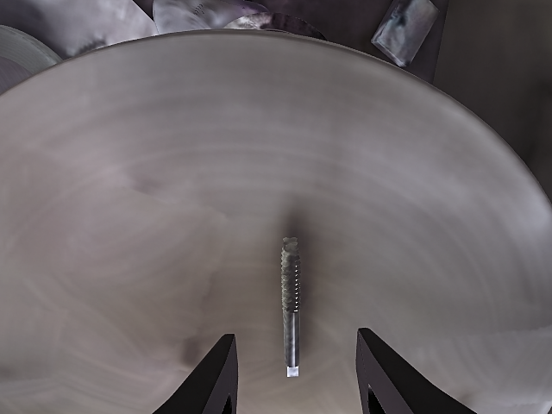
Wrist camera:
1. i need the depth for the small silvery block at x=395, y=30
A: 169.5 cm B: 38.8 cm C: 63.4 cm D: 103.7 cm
C
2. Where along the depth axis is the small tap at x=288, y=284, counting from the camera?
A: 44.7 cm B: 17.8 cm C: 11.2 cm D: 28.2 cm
C
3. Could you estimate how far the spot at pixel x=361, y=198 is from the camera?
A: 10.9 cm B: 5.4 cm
A
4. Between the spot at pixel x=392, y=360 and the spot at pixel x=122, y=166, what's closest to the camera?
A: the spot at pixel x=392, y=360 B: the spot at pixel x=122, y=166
A
